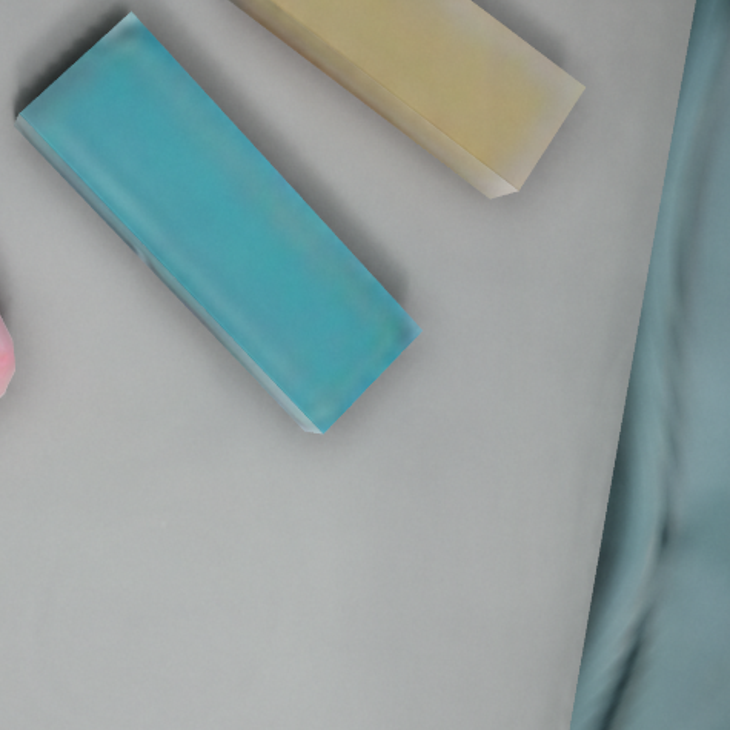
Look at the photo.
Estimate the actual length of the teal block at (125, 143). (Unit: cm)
roughly 9.1 centimeters
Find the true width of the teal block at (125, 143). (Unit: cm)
roughly 3.3 centimeters
